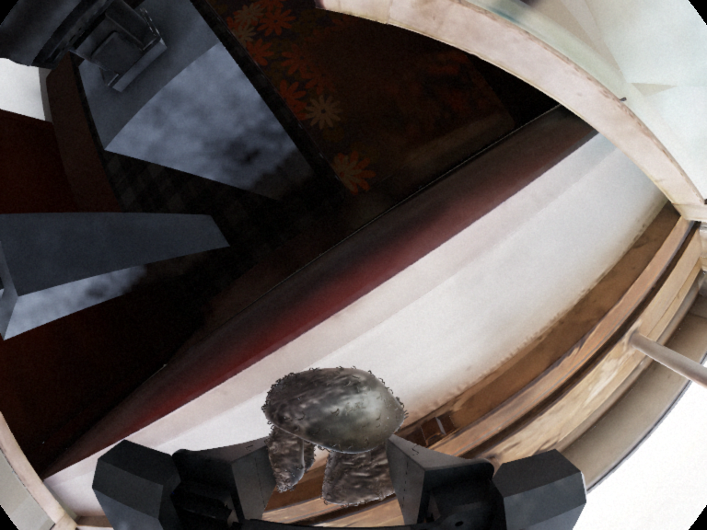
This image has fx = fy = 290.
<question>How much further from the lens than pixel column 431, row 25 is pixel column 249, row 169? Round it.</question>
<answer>by 0.37 m</answer>
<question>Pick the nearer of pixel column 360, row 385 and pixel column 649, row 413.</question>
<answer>Pixel column 360, row 385, I think.</answer>
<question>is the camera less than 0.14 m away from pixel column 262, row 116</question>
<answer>Nope</answer>
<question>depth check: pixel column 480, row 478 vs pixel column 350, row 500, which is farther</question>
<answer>The more distant is pixel column 350, row 500.</answer>
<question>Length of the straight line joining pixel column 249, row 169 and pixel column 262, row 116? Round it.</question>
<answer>Estimated: 0.16 m.</answer>
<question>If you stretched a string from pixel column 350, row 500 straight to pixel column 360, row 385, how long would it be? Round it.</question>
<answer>0.07 m</answer>
